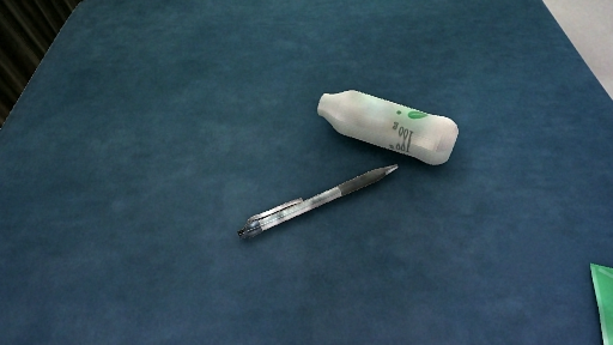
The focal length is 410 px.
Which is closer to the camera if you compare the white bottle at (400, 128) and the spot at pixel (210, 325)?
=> In the depth comparison of the white bottle at (400, 128) and the spot at pixel (210, 325), the closer one is the spot at pixel (210, 325).
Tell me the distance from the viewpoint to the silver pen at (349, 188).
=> The distance between the lens and the silver pen at (349, 188) is 33.3 cm.
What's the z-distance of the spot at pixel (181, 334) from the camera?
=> Along the camera's viewing axis, the spot at pixel (181, 334) is 28.2 cm out.
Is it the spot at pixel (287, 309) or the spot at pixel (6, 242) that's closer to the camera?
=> In this photo, of the spot at pixel (287, 309) and the spot at pixel (6, 242), the one closer to the camera is the spot at pixel (287, 309).
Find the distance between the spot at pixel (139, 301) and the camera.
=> From the lens, the spot at pixel (139, 301) is about 29.9 cm away.
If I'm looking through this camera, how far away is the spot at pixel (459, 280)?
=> The distance between the lens and the spot at pixel (459, 280) is 28.8 cm.
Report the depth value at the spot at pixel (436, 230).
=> From where the picture was taken, the spot at pixel (436, 230) is about 31.2 cm away.
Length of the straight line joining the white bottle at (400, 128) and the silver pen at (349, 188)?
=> The vector from the white bottle at (400, 128) to the silver pen at (349, 188) has a length of 6.4 cm.
